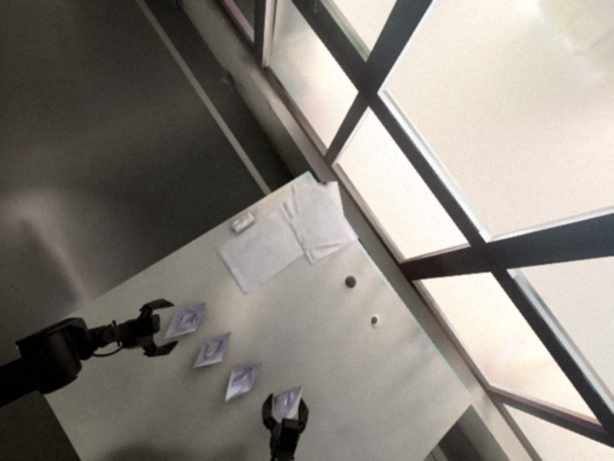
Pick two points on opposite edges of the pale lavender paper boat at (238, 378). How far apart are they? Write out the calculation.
Actual size ≈ 8.6 cm
Endpoints: (230, 375), (252, 385)
Size in pixels = sqrt((252 - 230)^2 + (385 - 375)^2) = 24 px
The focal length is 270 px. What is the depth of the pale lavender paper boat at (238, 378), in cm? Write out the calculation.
Distance = focal length * actual size / size in pixels = 270 * 8.6 / 24 = 96.8 cm
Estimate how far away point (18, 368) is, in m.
0.54
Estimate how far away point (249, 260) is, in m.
1.09
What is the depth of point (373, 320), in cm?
114.1
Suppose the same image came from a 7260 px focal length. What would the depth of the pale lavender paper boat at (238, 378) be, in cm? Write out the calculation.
Distance = focal length * actual size / size in pixels = 7260 * 8.6 / 24 = 2601.5 cm
